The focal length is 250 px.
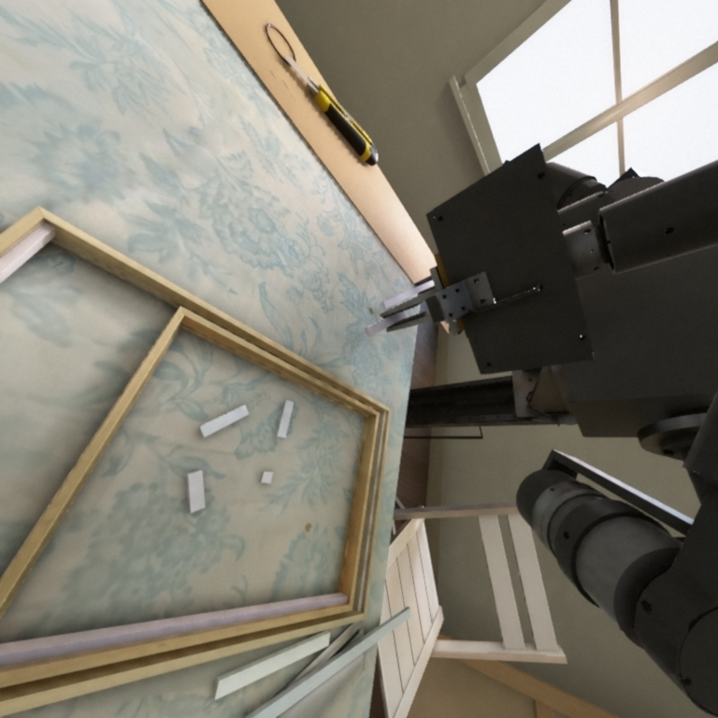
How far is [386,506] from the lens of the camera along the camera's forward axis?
37.6cm

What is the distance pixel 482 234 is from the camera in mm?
199

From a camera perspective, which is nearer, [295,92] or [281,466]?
[281,466]

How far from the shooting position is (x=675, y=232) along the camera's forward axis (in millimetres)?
145

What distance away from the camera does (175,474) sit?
0.20 m

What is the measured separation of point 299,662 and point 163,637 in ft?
0.49

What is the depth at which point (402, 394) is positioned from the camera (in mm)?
469

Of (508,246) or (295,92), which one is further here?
(295,92)

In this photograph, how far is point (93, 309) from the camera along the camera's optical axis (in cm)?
18.6

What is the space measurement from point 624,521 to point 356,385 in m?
0.29

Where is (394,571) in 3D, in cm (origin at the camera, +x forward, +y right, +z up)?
(80.8, 11.6, -68.4)

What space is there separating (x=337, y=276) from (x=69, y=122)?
0.28 m

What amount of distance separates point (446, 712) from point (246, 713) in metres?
1.65

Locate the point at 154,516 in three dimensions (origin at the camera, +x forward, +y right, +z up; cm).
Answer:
(18.8, -15.3, -11.8)

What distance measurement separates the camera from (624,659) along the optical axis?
1017mm

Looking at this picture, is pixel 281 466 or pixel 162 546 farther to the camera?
pixel 281 466

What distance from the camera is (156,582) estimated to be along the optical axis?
182 mm
